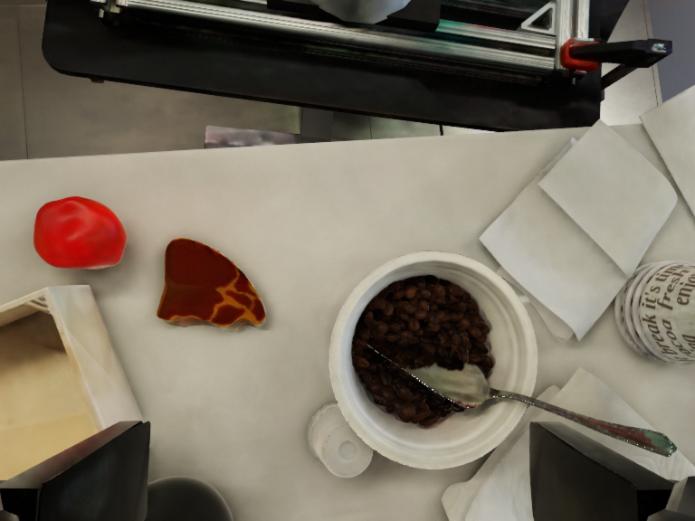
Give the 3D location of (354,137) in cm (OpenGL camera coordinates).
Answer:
(1.8, 34.7, -127.3)

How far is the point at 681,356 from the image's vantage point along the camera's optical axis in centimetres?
37.1

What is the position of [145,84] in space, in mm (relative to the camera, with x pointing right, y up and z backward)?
(-210, 182, -461)

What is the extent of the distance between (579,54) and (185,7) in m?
0.398

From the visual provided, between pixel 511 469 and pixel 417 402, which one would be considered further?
pixel 511 469

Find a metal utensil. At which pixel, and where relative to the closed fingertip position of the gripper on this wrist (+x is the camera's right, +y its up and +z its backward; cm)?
(435, 372), offset (7.0, -3.8, -23.3)

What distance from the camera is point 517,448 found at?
0.379 m

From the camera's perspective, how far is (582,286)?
15.45 inches

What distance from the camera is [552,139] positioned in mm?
411

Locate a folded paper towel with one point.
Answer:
(595,221)

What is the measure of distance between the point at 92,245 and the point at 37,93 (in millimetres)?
1148

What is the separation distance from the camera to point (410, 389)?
34.1 cm

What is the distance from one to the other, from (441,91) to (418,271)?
254 millimetres

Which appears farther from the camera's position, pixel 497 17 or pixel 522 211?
pixel 497 17

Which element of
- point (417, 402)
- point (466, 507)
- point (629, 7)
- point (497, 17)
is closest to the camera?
point (417, 402)

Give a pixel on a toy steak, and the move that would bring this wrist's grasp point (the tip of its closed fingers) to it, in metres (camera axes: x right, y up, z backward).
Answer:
(201, 279), offset (-0.111, 0.033, -0.236)

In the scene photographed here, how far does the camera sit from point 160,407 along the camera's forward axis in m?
0.350

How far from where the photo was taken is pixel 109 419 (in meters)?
0.296

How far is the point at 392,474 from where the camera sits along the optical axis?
1.221 feet

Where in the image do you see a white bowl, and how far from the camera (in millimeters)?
(499, 414), 337 millimeters

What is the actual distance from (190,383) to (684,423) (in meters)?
0.436
